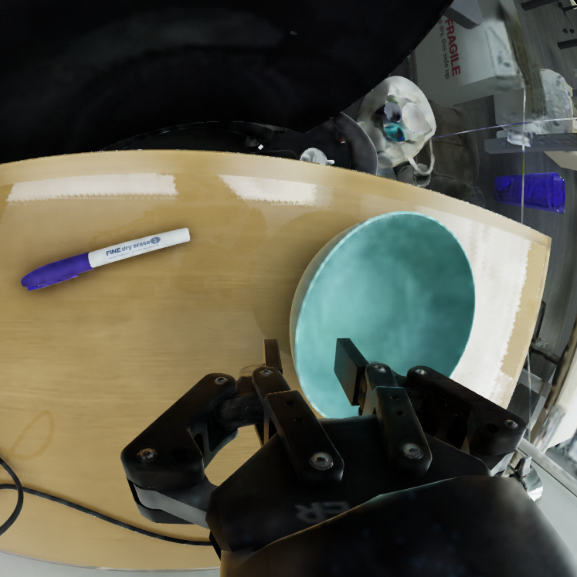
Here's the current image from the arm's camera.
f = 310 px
Q1. Is the point at 87,517 more distant from the camera than 60 cm?
A: Yes B: No
A1. B: No

Q2. Is the point at 391,215 more distant from the camera than 40 cm?
A: Yes B: No
A2. B: No

Q3. Is the point at 190,301 more distant from the camera than 35 cm?
A: No B: Yes
A3. A: No

Q4. Is the point at 184,436 more distant from the camera than 20 cm?
A: No B: Yes
A4. A: No

Q5. Is the point at 298,224 more distant from the camera than 40 cm?
A: No B: Yes
A5. A: No

